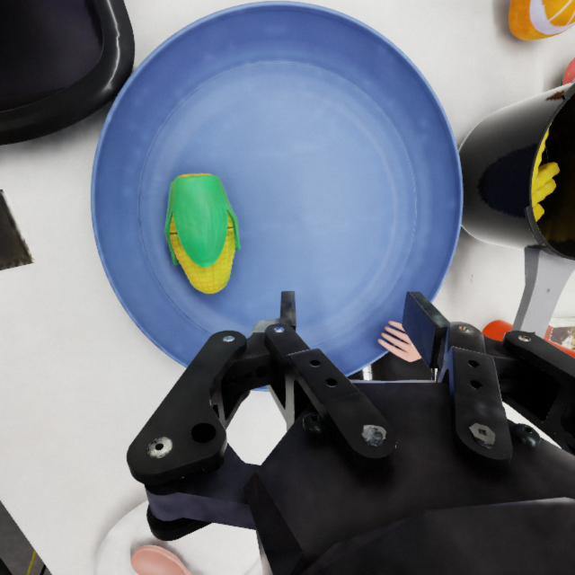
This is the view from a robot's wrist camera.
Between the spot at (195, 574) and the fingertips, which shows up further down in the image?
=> The spot at (195, 574).
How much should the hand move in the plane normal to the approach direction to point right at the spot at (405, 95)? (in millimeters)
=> Right: 47 mm; up: 108 mm.
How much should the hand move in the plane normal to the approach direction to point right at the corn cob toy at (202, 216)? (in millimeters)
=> Left: 84 mm; up: 38 mm.
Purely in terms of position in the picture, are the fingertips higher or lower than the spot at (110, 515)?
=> Higher.
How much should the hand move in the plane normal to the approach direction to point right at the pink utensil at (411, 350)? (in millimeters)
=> Right: 64 mm; down: 71 mm.
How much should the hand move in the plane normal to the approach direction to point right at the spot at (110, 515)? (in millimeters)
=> Left: 191 mm; down: 225 mm.
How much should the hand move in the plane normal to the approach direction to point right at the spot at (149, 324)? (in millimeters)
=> Left: 128 mm; down: 35 mm.
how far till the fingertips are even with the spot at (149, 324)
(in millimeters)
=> 33 mm.
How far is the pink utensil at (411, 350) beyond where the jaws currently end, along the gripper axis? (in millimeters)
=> 55 mm.
